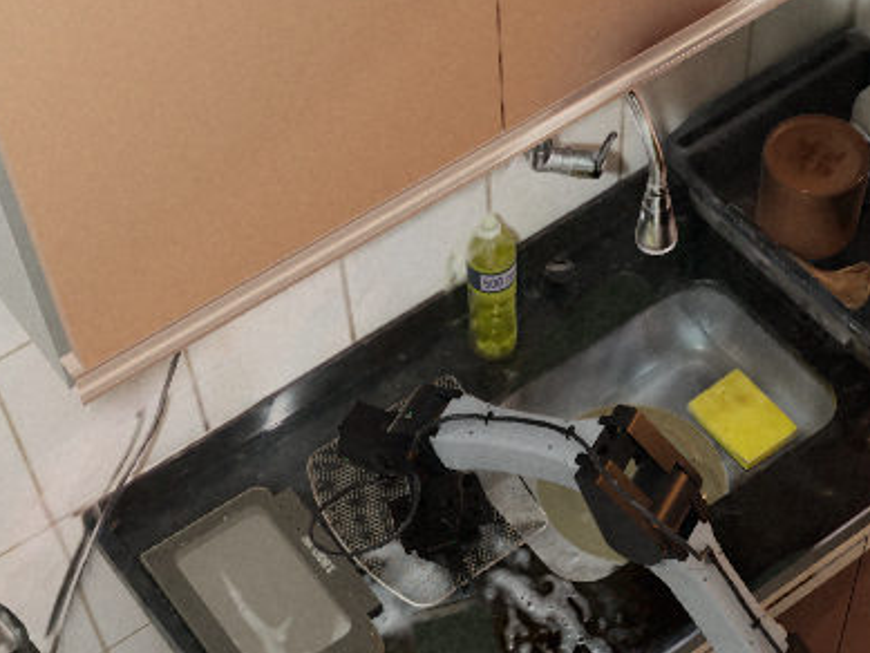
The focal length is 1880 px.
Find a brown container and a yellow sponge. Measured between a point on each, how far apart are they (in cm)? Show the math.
Brown container: at (826, 173), depth ~ 224.6 cm
Yellow sponge: at (732, 412), depth ~ 235.0 cm
Offset in the image plane ~ 30.5 cm
Depth offset = 235.0 - 224.6 = 10.4 cm
Distance = sqrt(offset in the image plane**2 + depth offset**2) = sqrt(30.5**2 + 10.4**2) = 32.2 cm
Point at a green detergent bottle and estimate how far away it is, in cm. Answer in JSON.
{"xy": [495, 320], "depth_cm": 222.6}
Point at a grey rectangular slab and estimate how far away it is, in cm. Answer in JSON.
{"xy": [267, 584], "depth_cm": 208.3}
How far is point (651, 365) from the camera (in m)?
2.419
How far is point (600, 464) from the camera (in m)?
1.694
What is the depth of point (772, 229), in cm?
231.6
